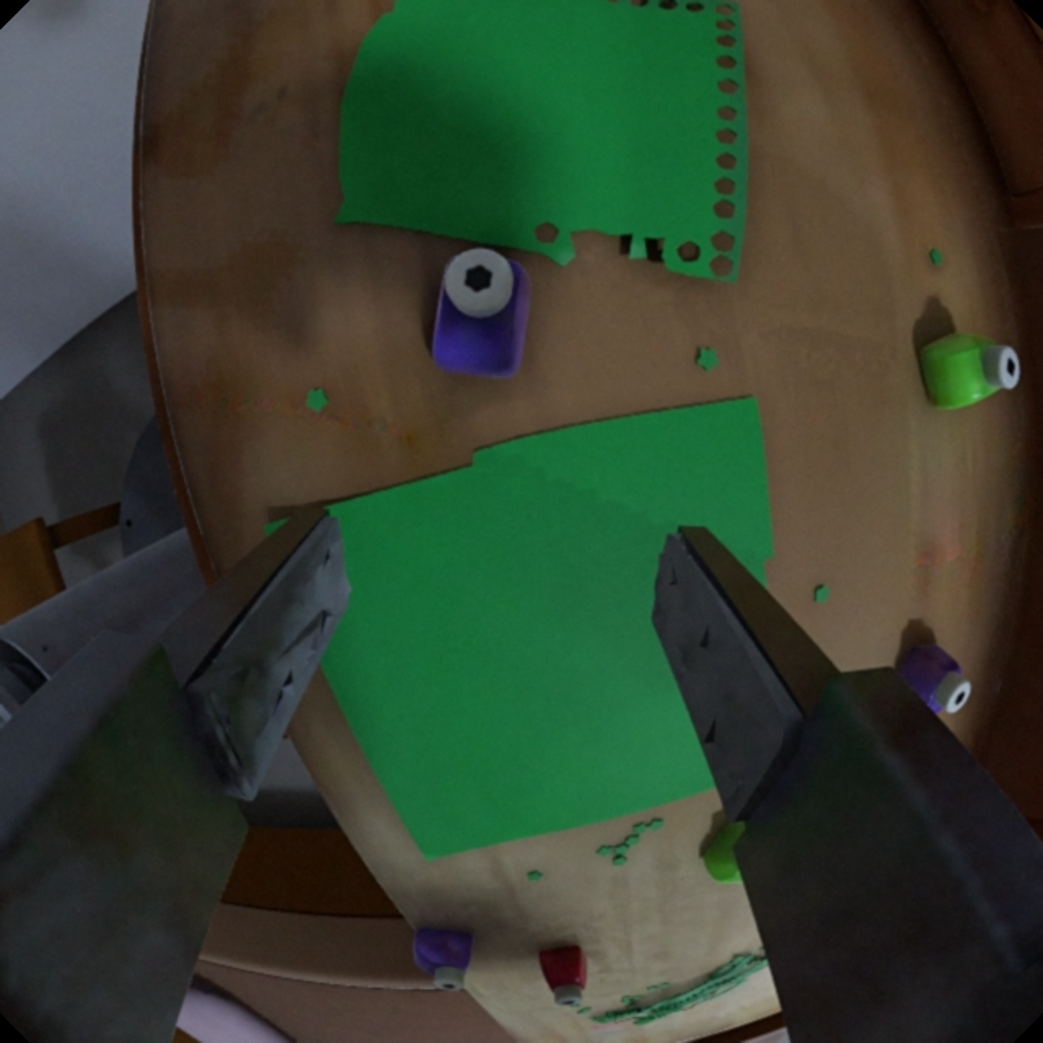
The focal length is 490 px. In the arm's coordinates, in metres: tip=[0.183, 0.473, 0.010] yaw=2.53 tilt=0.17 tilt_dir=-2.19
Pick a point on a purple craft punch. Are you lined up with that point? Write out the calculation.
Purple craft punch: at (489, 338)
Where the gripper would land: (505, 486)
Gap right in the picture ≈ -0.006 m
Gap up in the picture ≈ 0.040 m
Picture right, in the arm's axes = (cos(yaw), sin(yaw)) = (cos(2.53), sin(2.53)) = (-0.819, 0.574)
Picture up, in the arm's axes = (-sin(yaw), cos(yaw)) = (-0.574, -0.819)
Move = gap right × picture right + gap up × picture up = -0.006 × (-0.819, 0.574) + 0.040 × (-0.574, -0.819) = (-0.018, -0.036) m
Target = tip + move = (0.183, 0.473) + (-0.018, -0.036) = (0.165, 0.437) m
Distance to move = √((-0.018)² + (-0.036)²) = 0.040 m
Lined up (within 0.02 m)? 0.040 ≥ 0.02, so no
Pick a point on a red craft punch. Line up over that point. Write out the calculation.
Red craft punch: at (564, 983)
Where the gripper would land: (505, 486)
Gap right in the picture ≈ 0.043 m
Gap up in the picture ≈ -0.264 m
Picture right, in the arm's axes = (cos(yaw), sin(yaw)) = (cos(2.53), sin(2.53)) = (-0.819, 0.574)
Picture up, in the arm's axes = (-sin(yaw), cos(yaw)) = (-0.574, -0.819)
Move = gap right × picture right + gap up × picture up = 0.043 × (-0.819, 0.574) + (-0.264) × (-0.574, -0.819) = (0.116, 0.241) m
Target = tip + move = (0.183, 0.473) + (0.116, 0.241) = (0.299, 0.714) m
Distance to move = √(0.116² + 0.241²) = 0.267 m
Lined up already (within 0.02 m)? 0.267 ≥ 0.02, so no
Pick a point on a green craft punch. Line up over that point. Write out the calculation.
Green craft punch: at (994, 367)
Where the gripper would land: (505, 486)
Gap right in the picture ≈ 0.165 m
Gap up in the picture ≈ 0.059 m
Picture right, in the arm's axes = (cos(yaw), sin(yaw)) = (cos(2.53), sin(2.53)) = (-0.819, 0.574)
Picture up, in the arm's axes = (-sin(yaw), cos(yaw)) = (-0.574, -0.819)
Move = gap right × picture right + gap up × picture up = 0.165 × (-0.819, 0.574) + 0.059 × (-0.574, -0.819) = (-0.169, 0.046) m
Target = tip + move = (0.183, 0.473) + (-0.169, 0.046) = (0.014, 0.519) m
Distance to move = √((-0.169)² + 0.046²) = 0.175 m
Lined up already (within 0.02 m)? 0.175 ≥ 0.02, so no
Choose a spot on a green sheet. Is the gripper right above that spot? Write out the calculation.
Green sheet: at (462, 124)
Where the gripper would land: (505, 486)
Gap right in the picture ≈ -0.020 m
Gap up in the picture ≈ 0.113 m
Picture right, in the arm's axes = (cos(yaw), sin(yaw)) = (cos(2.53), sin(2.53)) = (-0.819, 0.574)
Picture up, in the arm's axes = (-sin(yaw), cos(yaw)) = (-0.574, -0.819)
Move = gap right × picture right + gap up × picture up = -0.020 × (-0.819, 0.574) + 0.113 × (-0.574, -0.819) = (-0.048, -0.104) m
Target = tip + move = (0.183, 0.473) + (-0.048, -0.104) = (0.135, 0.369) m
Distance to move = √((-0.048)² + (-0.104)²) = 0.115 m
Lined up (within 0.02 m)? 0.115 ≥ 0.02, so no
